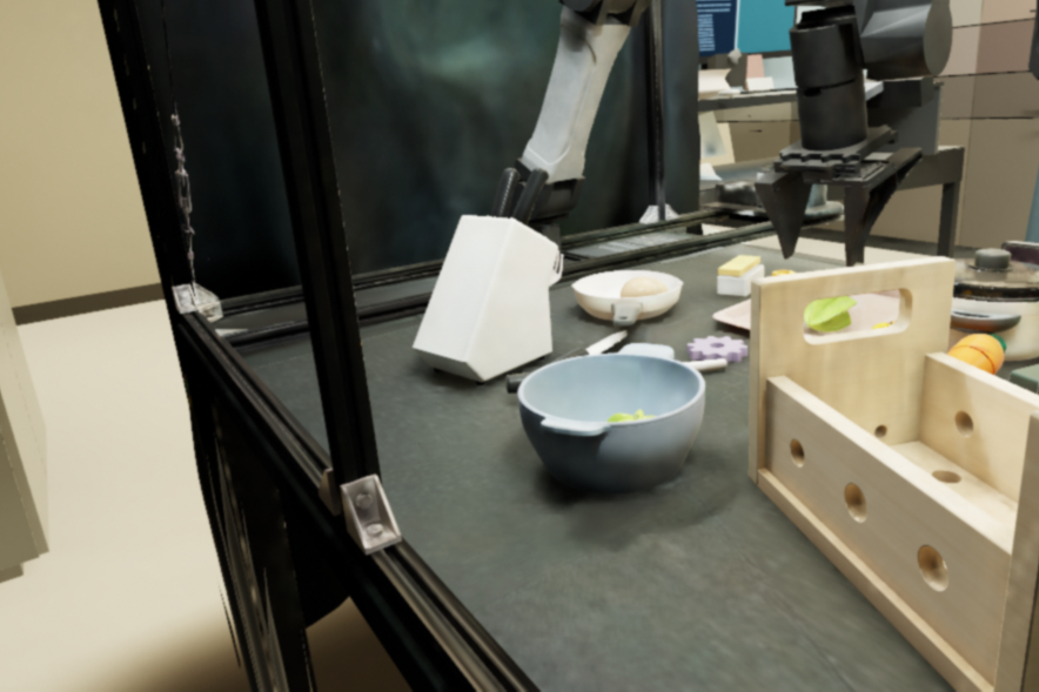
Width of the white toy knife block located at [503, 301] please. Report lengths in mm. 108
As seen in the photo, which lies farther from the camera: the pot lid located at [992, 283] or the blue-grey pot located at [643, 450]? pot lid
